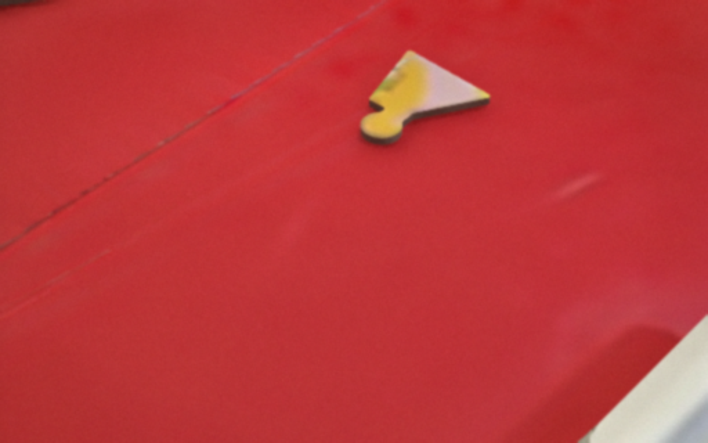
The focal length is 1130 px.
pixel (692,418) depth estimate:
4.7 inches
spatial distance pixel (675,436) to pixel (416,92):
5.2 inches
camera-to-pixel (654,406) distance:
4.7 inches
